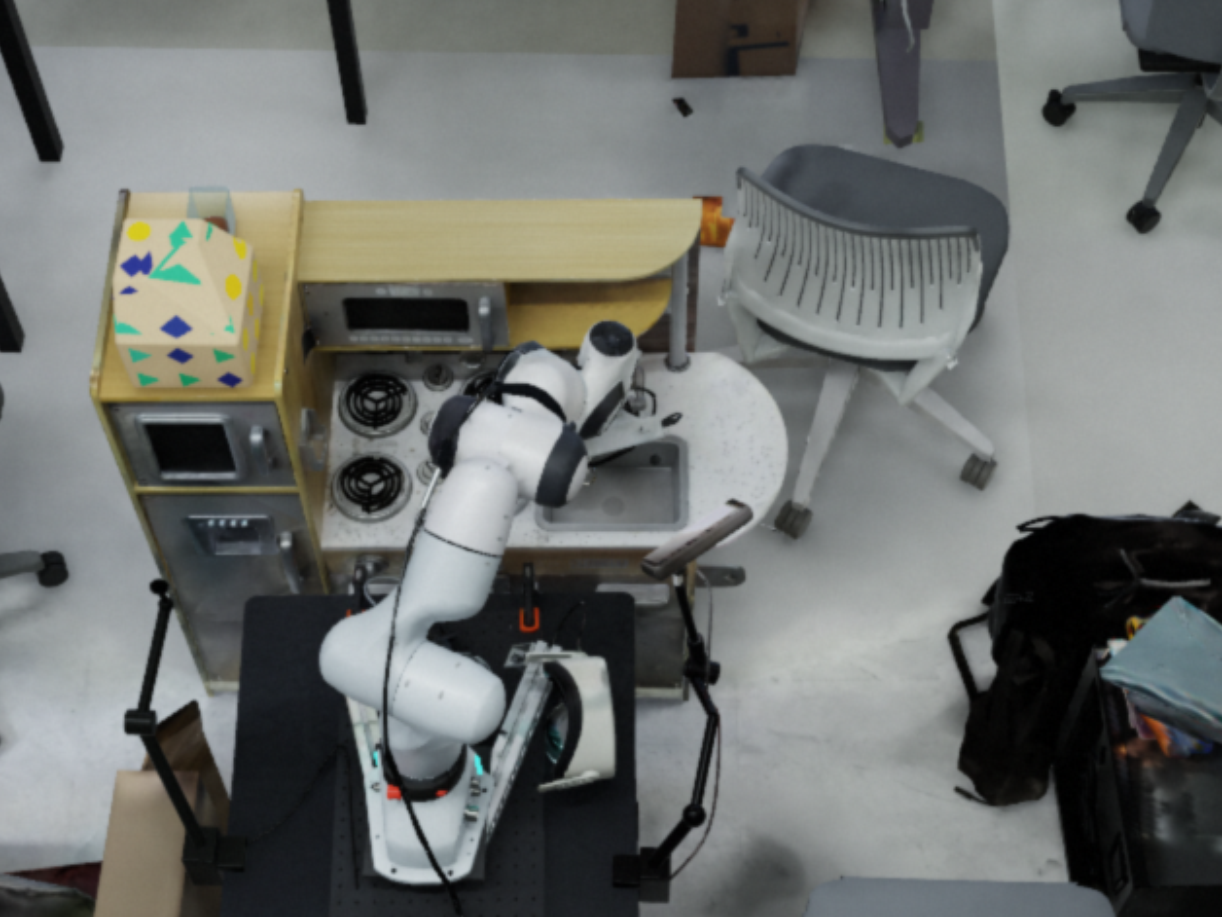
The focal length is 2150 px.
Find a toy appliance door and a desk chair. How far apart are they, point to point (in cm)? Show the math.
Toy appliance door: at (226, 437), depth: about 324.2 cm
Desk chair: at (882, 310), depth: about 378.5 cm
Gap in the image plane: about 109.2 cm
Depth gap = 378.5 - 324.2 = 54.3 cm
Distance = sqrt(gap in the image plane^2 + depth gap^2) = sqrt(109.2^2 + 54.3^2) = 122.0 cm
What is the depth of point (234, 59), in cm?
482.9
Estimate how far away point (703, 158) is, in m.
4.657
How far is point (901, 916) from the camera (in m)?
3.259
